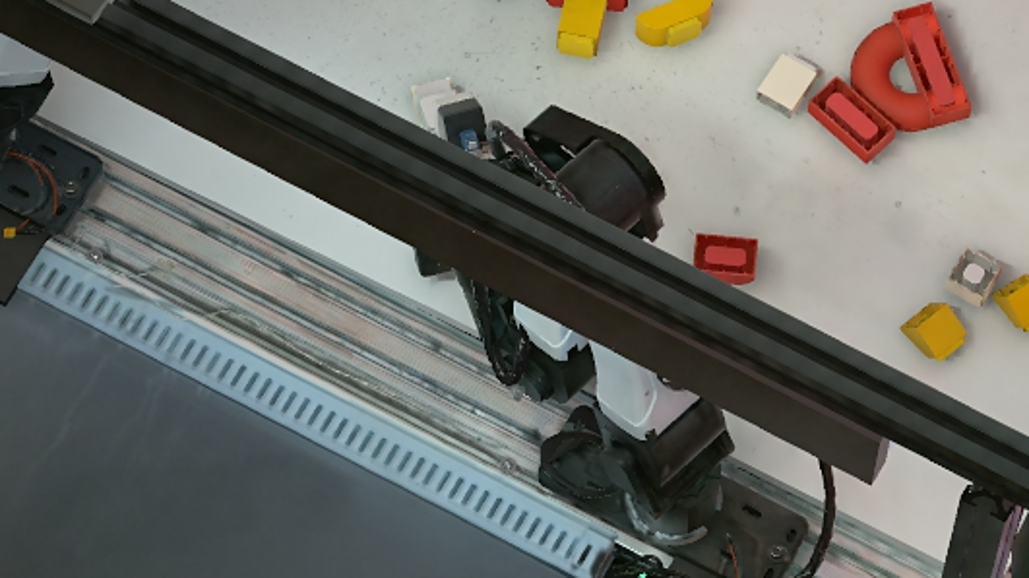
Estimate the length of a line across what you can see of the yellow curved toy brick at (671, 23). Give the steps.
True span: about 6.2 cm
Opposite edges: (637, 37), (710, 8)
Apparent span = sqrt((710 - 637)^2 + (37 - 8)^2) = 79 px
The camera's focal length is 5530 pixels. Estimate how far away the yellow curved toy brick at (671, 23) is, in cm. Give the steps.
Distance from the camera = focal length * true span / apparent span = 5530 * 6.2 / 79 = 434.0 cm
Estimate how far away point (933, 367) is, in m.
4.20
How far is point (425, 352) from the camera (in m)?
4.18
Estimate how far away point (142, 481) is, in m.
4.12
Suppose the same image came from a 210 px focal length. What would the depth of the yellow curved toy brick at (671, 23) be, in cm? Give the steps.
Distance from the camera = focal length * true span / apparent span = 210 * 6.2 / 79 = 16.5 cm
